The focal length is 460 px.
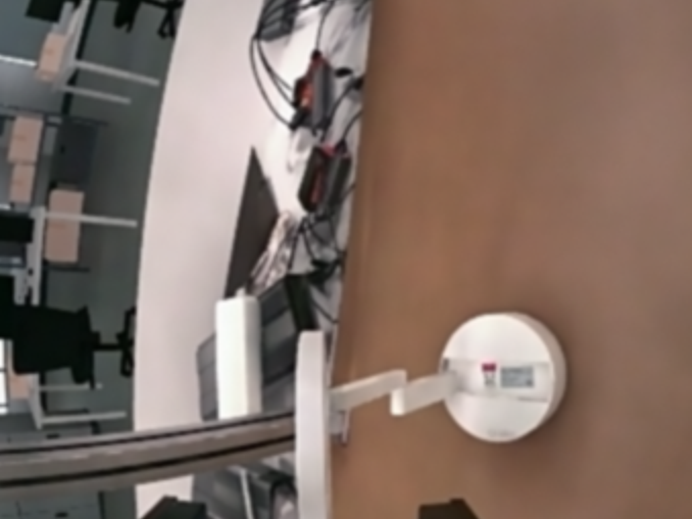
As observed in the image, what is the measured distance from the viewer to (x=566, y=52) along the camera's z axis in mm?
382

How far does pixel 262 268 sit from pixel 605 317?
49.8cm

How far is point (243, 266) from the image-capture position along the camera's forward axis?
0.749 m

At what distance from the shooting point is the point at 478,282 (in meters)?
0.443

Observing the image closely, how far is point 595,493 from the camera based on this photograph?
1.092 ft

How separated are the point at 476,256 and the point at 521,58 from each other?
0.212 metres

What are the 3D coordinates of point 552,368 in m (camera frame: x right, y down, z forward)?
(0.172, 0.090, 0.346)

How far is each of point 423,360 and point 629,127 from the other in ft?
1.034

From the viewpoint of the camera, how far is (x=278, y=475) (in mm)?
632

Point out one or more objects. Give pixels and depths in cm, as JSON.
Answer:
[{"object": "white foldable desk lamp", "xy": [482, 366], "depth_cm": 40.5}]

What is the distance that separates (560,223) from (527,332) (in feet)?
0.344

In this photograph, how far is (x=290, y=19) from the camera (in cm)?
70.5

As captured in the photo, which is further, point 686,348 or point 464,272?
point 464,272

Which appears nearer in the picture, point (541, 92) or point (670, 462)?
point (670, 462)

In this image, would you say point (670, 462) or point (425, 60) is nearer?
point (670, 462)

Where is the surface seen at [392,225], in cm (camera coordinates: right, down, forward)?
(5.4, -3.9, 52.5)

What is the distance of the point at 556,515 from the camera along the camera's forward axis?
0.355 meters

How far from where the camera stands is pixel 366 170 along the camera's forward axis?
55.9 centimetres
